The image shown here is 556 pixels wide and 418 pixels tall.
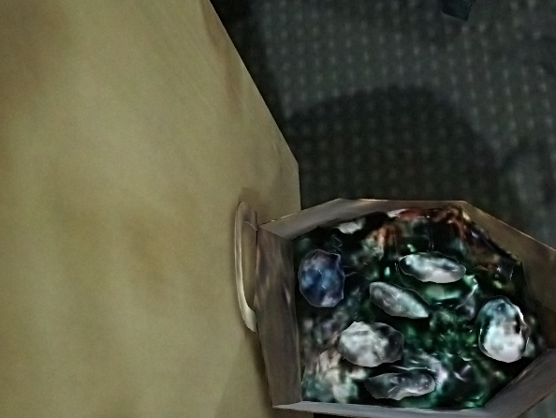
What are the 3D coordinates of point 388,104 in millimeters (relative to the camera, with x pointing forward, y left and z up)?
(1072, -167, 157)

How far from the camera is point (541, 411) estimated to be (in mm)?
930

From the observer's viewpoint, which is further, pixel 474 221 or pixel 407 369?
pixel 474 221

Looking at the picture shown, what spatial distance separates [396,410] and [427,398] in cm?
6.0

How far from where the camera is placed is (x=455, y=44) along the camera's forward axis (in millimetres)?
1075

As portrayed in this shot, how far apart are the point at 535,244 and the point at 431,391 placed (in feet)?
0.627

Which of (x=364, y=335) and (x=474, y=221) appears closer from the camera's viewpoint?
(x=364, y=335)

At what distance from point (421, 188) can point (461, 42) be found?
0.238m

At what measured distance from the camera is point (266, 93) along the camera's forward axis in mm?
1115

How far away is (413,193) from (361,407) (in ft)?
1.241

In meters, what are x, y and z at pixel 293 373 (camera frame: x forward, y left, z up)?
(0.775, -0.017, -0.177)

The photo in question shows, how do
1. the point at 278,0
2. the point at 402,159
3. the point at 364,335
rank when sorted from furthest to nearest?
the point at 278,0
the point at 402,159
the point at 364,335

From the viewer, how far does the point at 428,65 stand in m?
1.075

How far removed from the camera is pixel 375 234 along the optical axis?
32.39 inches

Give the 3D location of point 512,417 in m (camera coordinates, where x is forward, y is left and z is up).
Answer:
(0.621, -0.204, -0.182)

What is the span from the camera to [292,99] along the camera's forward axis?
43.47 inches

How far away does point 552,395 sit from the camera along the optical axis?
932 millimetres

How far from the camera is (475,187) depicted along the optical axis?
1.017m

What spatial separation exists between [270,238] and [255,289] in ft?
0.312

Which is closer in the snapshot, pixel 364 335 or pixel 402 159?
pixel 364 335

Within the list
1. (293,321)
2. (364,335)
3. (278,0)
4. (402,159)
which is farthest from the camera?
(278,0)

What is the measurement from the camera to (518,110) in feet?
3.385

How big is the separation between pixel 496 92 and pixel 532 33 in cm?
10.8
